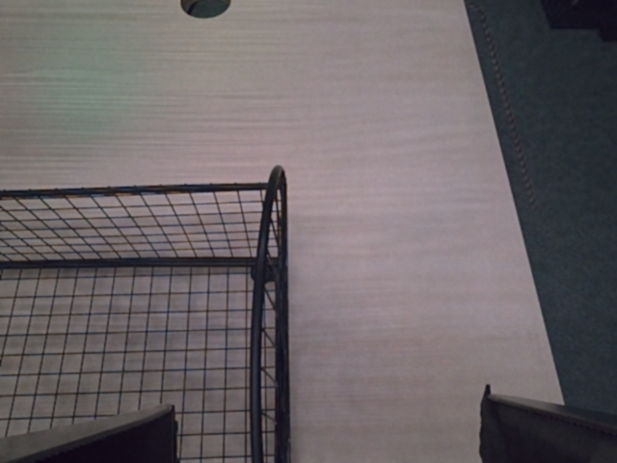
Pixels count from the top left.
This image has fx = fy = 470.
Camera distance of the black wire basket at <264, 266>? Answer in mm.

155 millimeters

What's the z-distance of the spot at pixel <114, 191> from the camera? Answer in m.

0.239 meters

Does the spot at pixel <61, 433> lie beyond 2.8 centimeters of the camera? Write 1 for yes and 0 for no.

1

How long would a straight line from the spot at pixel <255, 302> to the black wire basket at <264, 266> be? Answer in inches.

0.5 inches

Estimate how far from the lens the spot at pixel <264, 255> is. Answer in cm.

15.7 centimeters

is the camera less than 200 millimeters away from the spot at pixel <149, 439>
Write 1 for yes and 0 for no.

1

